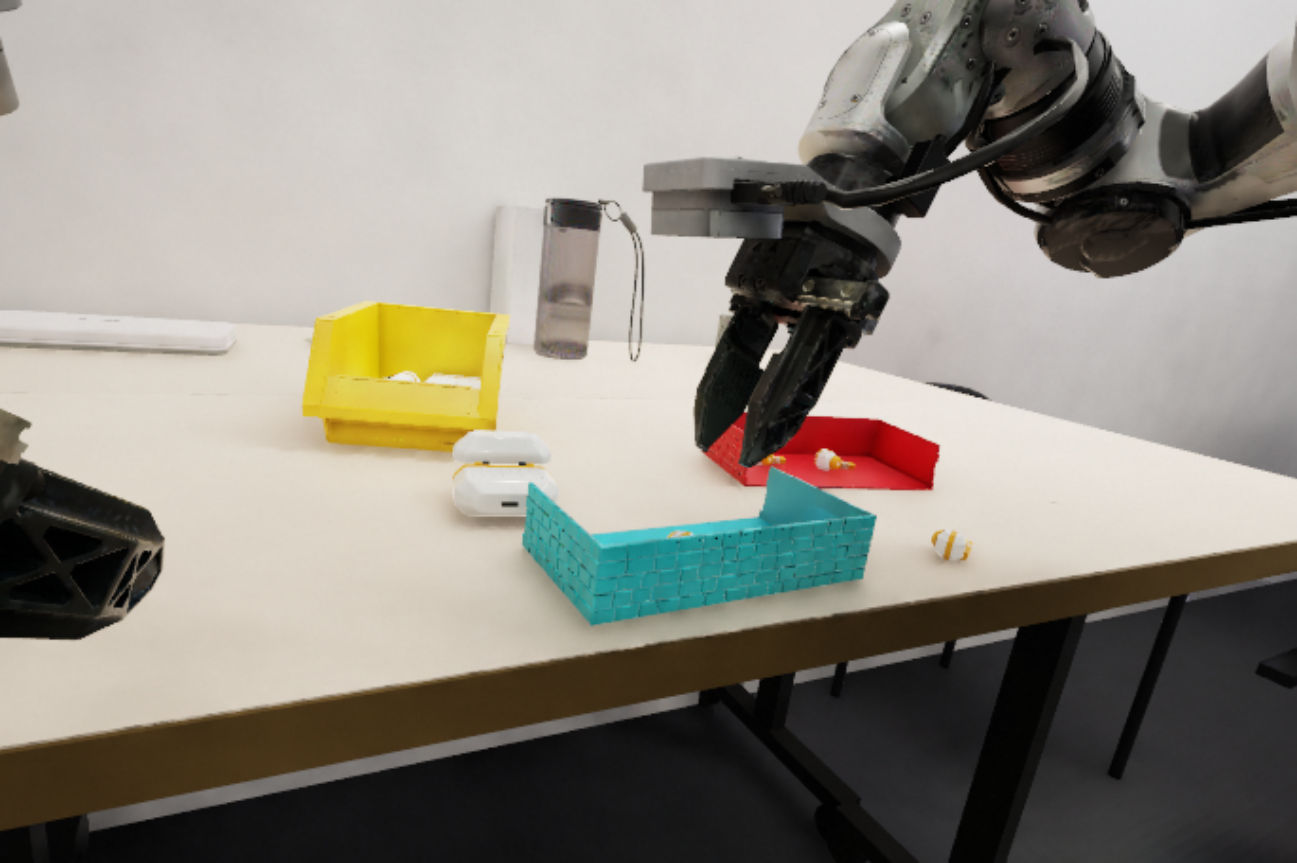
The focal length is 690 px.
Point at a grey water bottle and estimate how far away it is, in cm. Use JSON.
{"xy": [567, 311], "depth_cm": 85.3}
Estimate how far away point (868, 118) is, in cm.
28.4
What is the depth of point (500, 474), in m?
0.36
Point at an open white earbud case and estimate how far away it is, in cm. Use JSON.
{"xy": [498, 493], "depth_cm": 34.3}
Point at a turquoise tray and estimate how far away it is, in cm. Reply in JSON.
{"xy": [606, 578], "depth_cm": 26.0}
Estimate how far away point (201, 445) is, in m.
0.42
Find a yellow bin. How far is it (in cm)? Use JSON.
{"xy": [404, 337], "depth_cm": 57.4}
